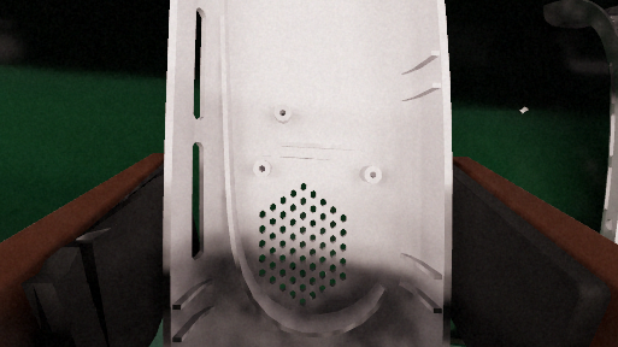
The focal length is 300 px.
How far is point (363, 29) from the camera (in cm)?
7.3
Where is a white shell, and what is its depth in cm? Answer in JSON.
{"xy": [321, 6], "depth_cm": 7.5}
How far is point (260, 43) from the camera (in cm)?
7.3
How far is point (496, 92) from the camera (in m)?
0.212
